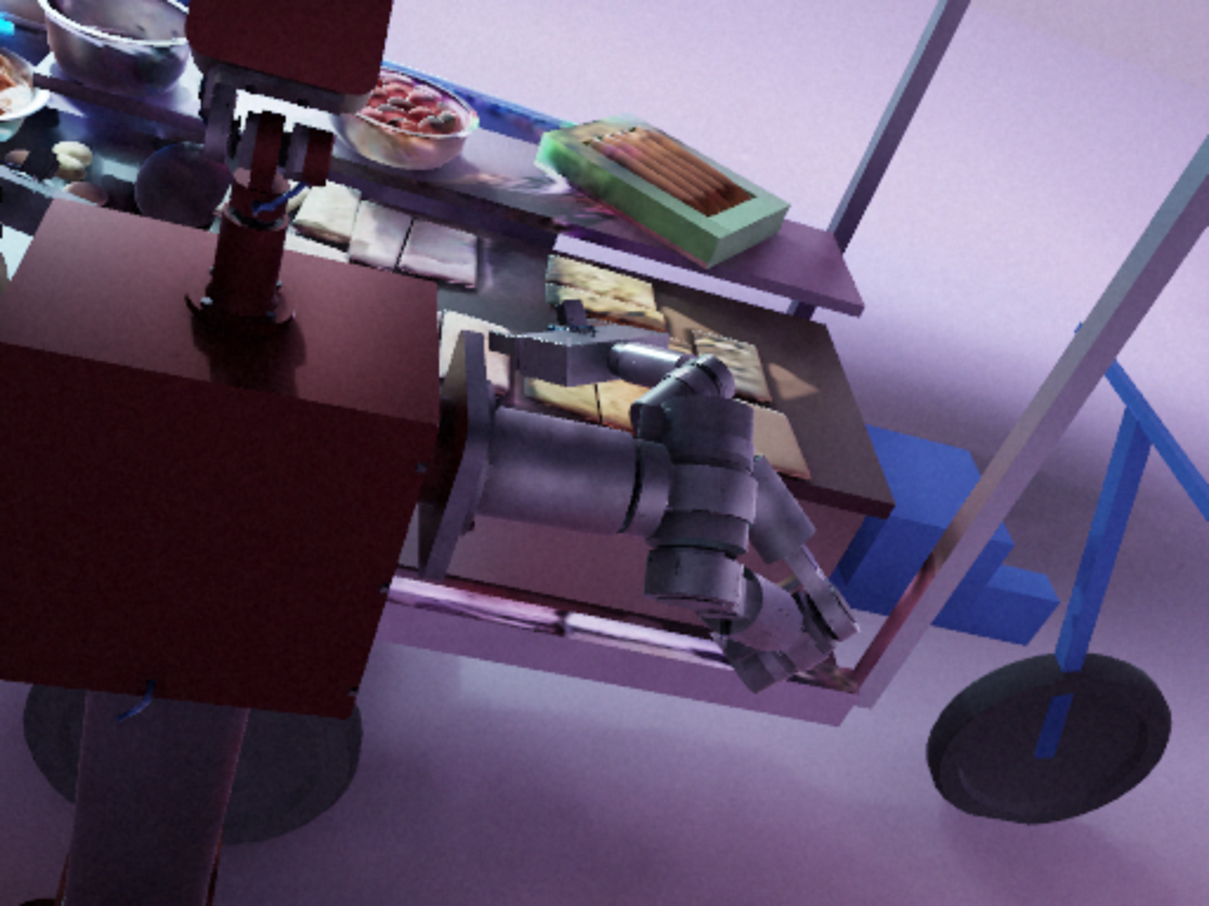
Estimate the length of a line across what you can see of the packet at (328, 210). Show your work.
Actual size ≈ 8.1 cm
Opposite edges: (302, 204), (356, 217)
Size in the image = √((356 - 302)² + (217 - 204)²) = 56 px
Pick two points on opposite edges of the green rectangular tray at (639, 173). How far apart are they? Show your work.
Actual size ≈ 41.0 cm
Opposite edges: (561, 129), (759, 242)
Size in the image = √((759 - 561)² + (242 - 129)²) = 228 px
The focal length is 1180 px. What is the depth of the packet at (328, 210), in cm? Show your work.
Distance = focal length × actual size / size in the image = 1180 × 8.1 / 56 = 170.7 cm
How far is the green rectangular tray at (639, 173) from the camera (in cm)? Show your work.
Distance = focal length × actual size / size in the image = 1180 × 41.0 / 228 = 212.2 cm
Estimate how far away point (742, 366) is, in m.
1.849
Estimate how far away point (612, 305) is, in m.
1.868
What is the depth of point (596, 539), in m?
1.737
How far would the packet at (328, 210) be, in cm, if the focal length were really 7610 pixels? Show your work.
Distance = focal length × actual size / size in the image = 7610 × 8.1 / 56 = 1100.7 cm
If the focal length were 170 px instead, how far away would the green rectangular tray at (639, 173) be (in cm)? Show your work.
Distance = focal length × actual size / size in the image = 170 × 41.0 / 228 = 30.6 cm
